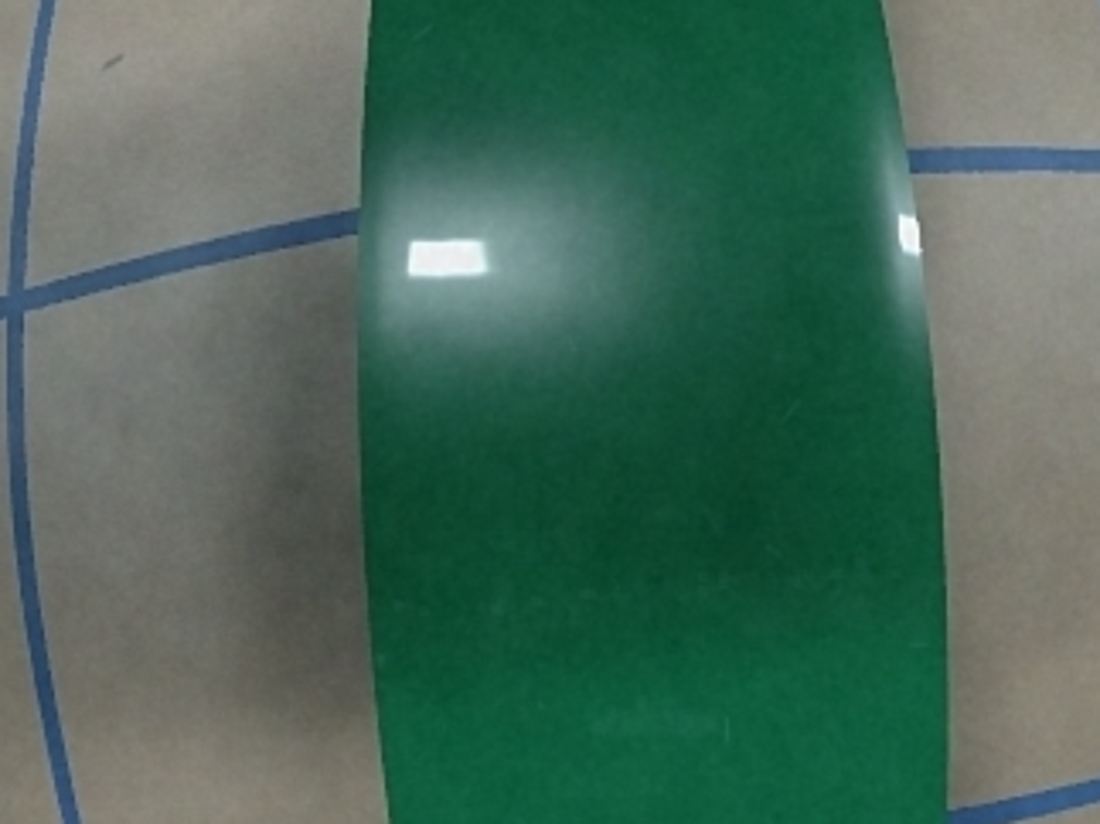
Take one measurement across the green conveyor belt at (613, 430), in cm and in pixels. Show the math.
Real size ≈ 15.0 cm
Endpoints: (361, 441), (936, 418)
Size in the image = √((936 − 361)² + (441 − 418)²) = 575 px
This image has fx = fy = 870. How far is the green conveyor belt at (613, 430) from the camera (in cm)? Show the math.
Distance from the camera = focal length × real size / size in the image = 870 × 15.0 / 575 = 22.7 cm
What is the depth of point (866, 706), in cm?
21.8
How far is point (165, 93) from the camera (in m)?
0.291
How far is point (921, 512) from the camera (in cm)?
21.6
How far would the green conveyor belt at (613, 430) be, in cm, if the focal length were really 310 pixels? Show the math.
Distance from the camera = focal length × real size / size in the image = 310 × 15.0 / 575 = 8.1 cm
